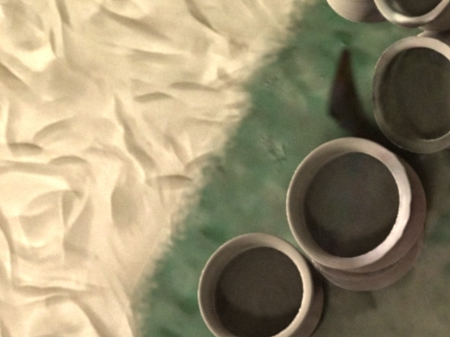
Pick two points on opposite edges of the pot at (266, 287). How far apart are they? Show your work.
Real size ≈ 19.1 cm
Opposite edges: (204, 266), (317, 322)
Size in pixels = √((317 - 204)² + (322 - 266)²) = 126 px
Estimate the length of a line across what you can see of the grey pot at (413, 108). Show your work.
Real size ≈ 16.7 cm
Opposite edges: (420, 33), (448, 147)
Size in pixels = √((448 - 420)² + (147 - 33)²) = 117 px
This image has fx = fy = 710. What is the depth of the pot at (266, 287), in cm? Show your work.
Distance from the camera = focal length × real size / size in pixels = 710 × 19.1 / 126 = 107.6 cm
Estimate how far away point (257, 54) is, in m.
1.277
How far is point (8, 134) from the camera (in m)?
1.410
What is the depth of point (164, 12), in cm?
136.7
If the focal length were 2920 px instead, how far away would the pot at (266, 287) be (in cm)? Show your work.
Distance from the camera = focal length × real size / size in pixels = 2920 × 19.1 / 126 = 442.6 cm
